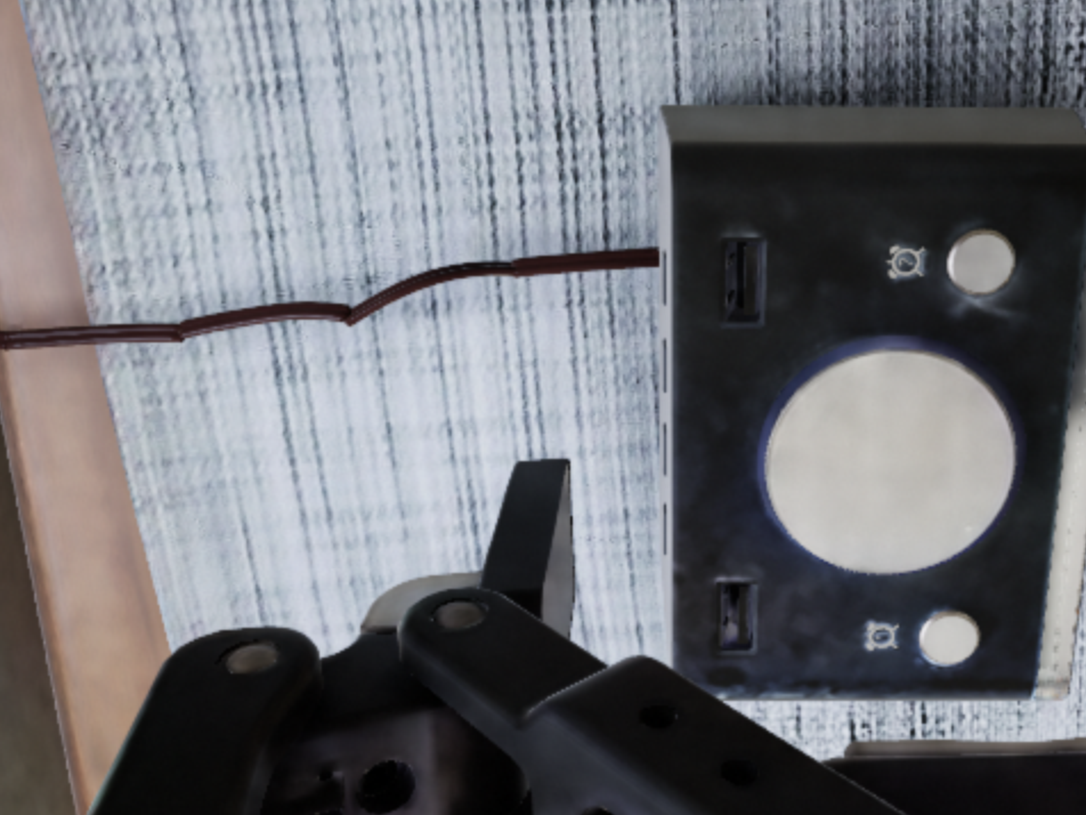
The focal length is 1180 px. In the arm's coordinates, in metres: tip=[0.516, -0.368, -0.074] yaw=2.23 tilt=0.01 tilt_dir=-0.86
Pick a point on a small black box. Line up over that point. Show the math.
Small black box: pixel (815, 263)
Where the gripper would land: (856, 445)
Gap right in the picture ≈ -0.007 m
Gap up in the picture ≈ 0.028 m
Picture right, in the arm's axes = (cos(yaw), sin(yaw)) = (cos(2.23), sin(2.23)) = (-0.612, 0.790)
Picture up, in the arm's axes = (-sin(yaw), cos(yaw)) = (-0.790, -0.612)
Move = gap right × picture right + gap up × picture up = -0.007 × (-0.612, 0.790) + 0.028 × (-0.790, -0.612) = (-0.018, -0.023) m
Goal = tip + move = (0.516, -0.368) + (-0.018, -0.023) = (0.498, -0.391) m
Length of the move = √((-0.018)² + (-0.023)²) = 0.029 m
Lined up already (within 0.02 m)? 0.029 ≥ 0.02, so no
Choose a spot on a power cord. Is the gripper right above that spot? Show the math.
Power cord: pixel (26, 341)
Where the gripper would land: (856, 445)
Gap right in the picture ≈ -0.165 m
Gap up in the picture ≈ -0.002 m
Picture right, in the arm's axes = (cos(yaw), sin(yaw)) = (cos(2.23), sin(2.23)) = (-0.612, 0.790)
Picture up, in the arm's axes = (-sin(yaw), cos(yaw)) = (-0.790, -0.612)
Move = gap right × picture right + gap up × picture up = -0.165 × (-0.612, 0.790) + (-0.002) × (-0.790, -0.612) = (0.103, -0.129) m
Goal = tip + move = (0.516, -0.368) + (0.103, -0.129) = (0.619, -0.497) m
Length of the move = √(0.103² + (-0.129)²) = 0.165 m
Lined up (within 0.02 m)? 0.165 ≥ 0.02, so no
